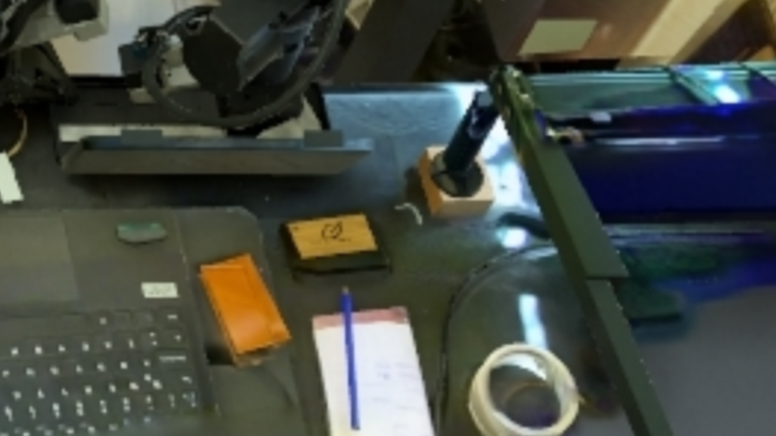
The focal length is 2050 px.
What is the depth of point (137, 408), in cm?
158.9
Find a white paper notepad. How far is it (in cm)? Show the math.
Pixel: (408, 434)
Edge pixels: (318, 397), (424, 384)
Size in pixels = sqrt((424 - 318)^2 + (397 - 384)^2) = 107 px
Actual size: about 9.2 cm
Depth = focal length * actual size / size in pixels = 2050 * 9.2 / 107 = 176.3 cm
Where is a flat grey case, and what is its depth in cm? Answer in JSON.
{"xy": [293, 157], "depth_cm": 170.4}
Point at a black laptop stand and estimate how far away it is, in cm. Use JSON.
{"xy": [261, 422], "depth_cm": 162.4}
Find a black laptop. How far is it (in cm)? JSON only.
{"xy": [30, 402], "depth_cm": 156.6}
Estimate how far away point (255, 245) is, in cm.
170.7
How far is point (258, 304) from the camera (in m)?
1.666
